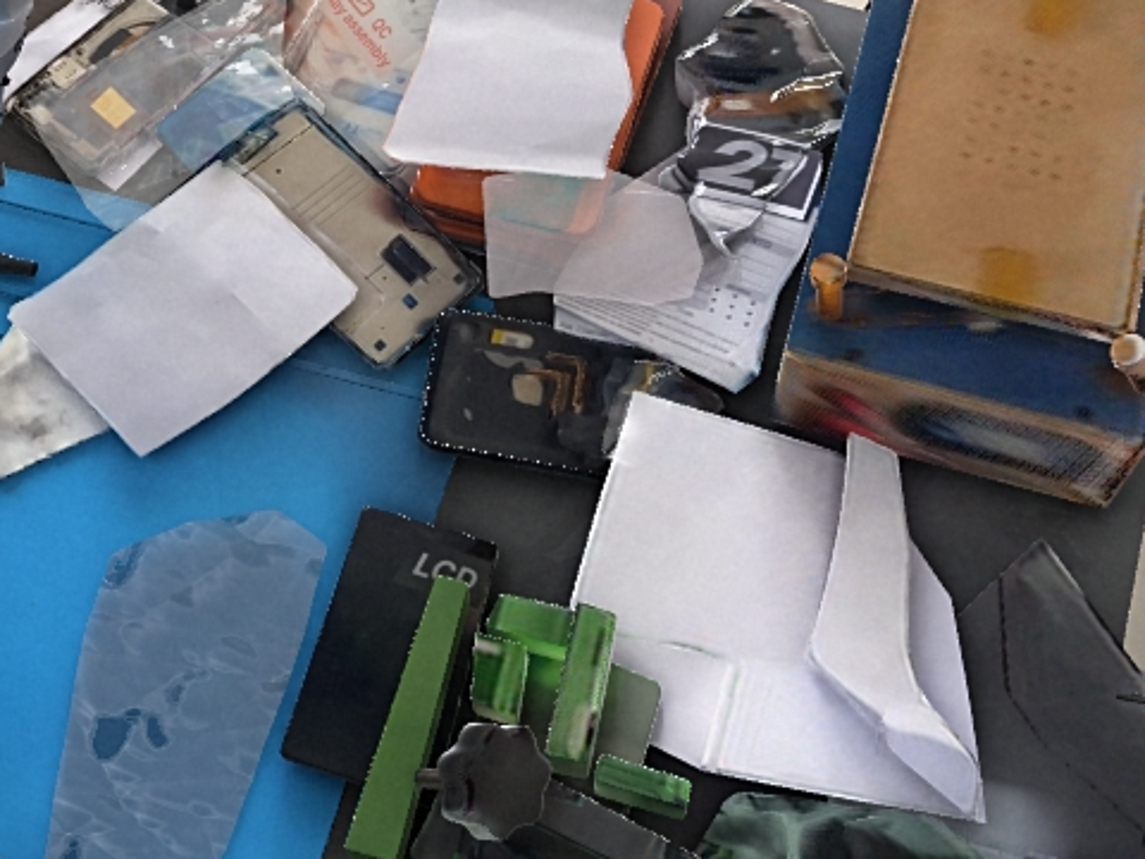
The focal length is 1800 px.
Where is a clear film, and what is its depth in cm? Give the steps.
Location: (206, 640)
Opposite edges: (71, 701), (257, 763)
Apparent size = sqrt((257 - 71)**2 + (763 - 701)**2) = 196 px
Physical size ~ 8.8 cm
Distance = focal length * physical size / apparent size = 1800 * 8.8 / 196 = 80.8 cm
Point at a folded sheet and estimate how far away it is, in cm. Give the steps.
Location: (700, 592)
Opposite edges: (582, 564), (958, 636)
Apparent size = sqrt((958 - 582)**2 + (636 - 564)**2) = 383 px
Physical size ~ 17.5 cm
Distance = focal length * physical size / apparent size = 1800 * 17.5 / 383 = 82.2 cm
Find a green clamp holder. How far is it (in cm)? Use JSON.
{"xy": [585, 719], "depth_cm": 75.3}
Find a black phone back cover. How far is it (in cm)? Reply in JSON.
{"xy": [537, 373], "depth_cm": 87.2}
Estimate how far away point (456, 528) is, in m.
0.848
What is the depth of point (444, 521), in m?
0.850
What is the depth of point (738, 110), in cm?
94.7
